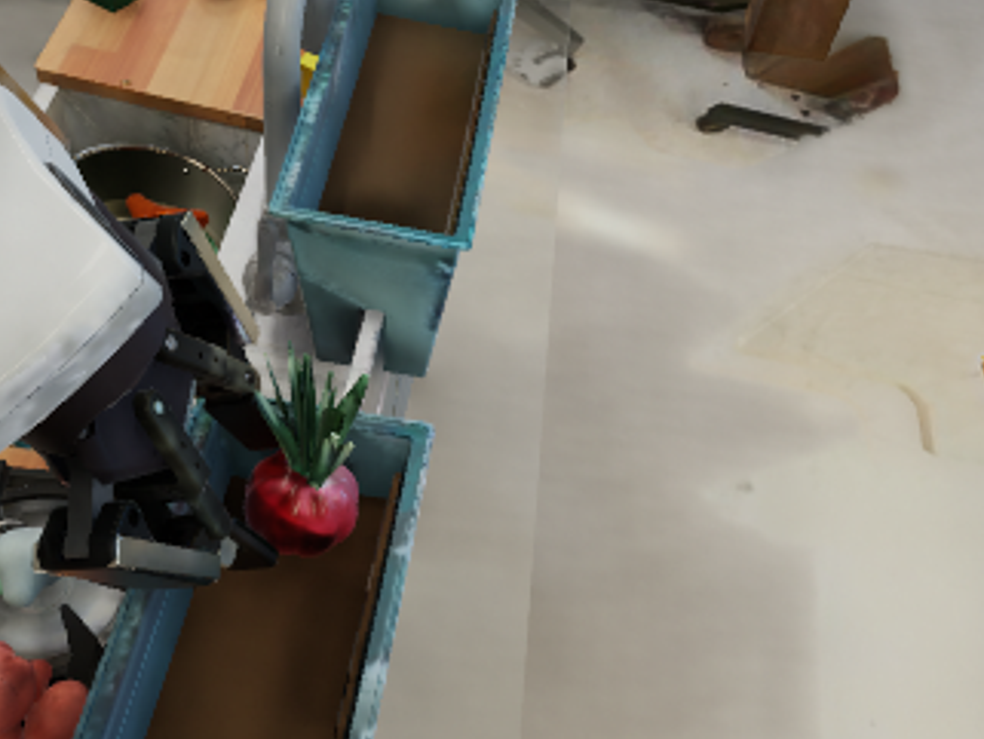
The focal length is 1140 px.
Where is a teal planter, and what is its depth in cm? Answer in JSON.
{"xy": [396, 111], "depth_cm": 68.5}
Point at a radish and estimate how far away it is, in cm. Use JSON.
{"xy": [280, 507], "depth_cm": 47.0}
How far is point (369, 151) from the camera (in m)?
0.662
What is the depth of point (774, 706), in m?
1.341
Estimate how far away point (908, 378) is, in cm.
171.5
